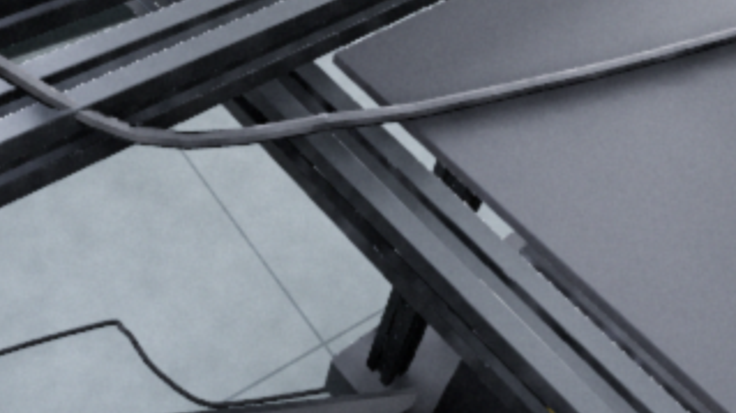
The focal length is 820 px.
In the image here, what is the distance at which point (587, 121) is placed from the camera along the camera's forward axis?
13.10 inches

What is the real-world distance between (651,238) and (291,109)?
0.141 meters

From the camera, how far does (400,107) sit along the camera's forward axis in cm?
31.0

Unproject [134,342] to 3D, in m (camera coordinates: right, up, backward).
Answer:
(-0.298, -0.174, -1.038)

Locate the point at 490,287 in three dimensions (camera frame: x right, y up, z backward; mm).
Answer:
(42, -28, -290)

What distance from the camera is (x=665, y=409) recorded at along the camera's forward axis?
0.266 meters

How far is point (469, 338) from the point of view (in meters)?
0.293

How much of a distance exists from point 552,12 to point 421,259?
15.0 centimetres

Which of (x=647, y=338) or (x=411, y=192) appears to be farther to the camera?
(x=411, y=192)

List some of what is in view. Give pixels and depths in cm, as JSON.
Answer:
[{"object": "cable", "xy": [554, 81], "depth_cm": 33.5}]

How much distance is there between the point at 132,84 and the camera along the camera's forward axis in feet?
0.897

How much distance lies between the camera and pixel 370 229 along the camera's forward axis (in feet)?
1.032

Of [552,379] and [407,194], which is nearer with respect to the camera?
[552,379]

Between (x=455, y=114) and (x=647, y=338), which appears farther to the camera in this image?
(x=455, y=114)

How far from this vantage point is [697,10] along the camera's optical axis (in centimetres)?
39.1

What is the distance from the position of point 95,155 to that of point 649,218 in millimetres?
201

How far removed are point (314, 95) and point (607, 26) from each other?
0.140 m

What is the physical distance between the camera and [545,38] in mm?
361
